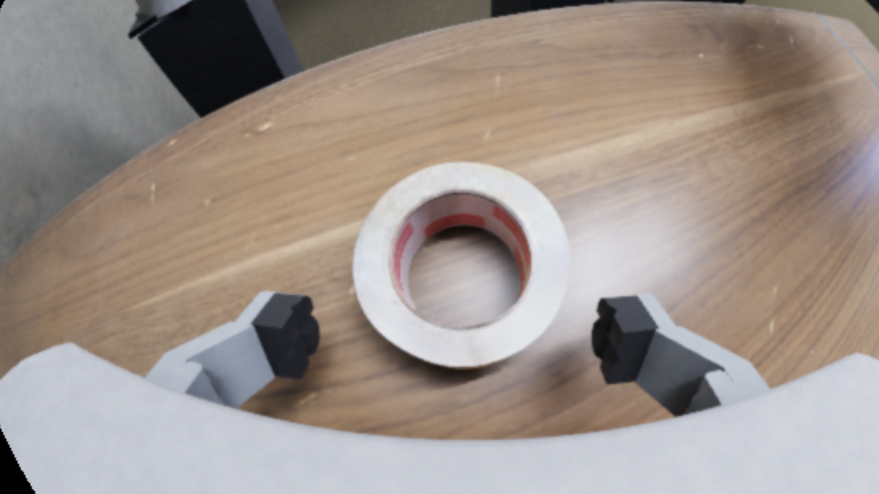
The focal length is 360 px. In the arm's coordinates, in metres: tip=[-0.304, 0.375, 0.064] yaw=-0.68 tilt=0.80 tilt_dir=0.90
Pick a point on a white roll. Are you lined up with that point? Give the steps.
White roll: at (404, 231)
Spot straight below the gripper: (458, 330)
Error right in the picture ≈ -0.017 m
Error up in the picture ≈ 0.029 m
Picture right, in the arm's axes = (cos(yaw), sin(yaw)) = (cos(-0.68), sin(-0.68)) = (0.778, -0.629)
Picture up, in the arm's axes = (-sin(yaw), cos(yaw)) = (0.629, 0.778)
Move = error right * picture right + error up * picture up = -0.017 * (0.778, -0.629) + 0.029 * (0.629, 0.778) = (0.005, 0.033) m
Goal = tip + move = (-0.304, 0.375) + (0.005, 0.033) = (-0.299, 0.408) m
Distance to move = sqrt(0.005^2 + 0.033^2) = 0.033 m
Lined up (within 0.02 m)? 0.033 >= 0.02, so no
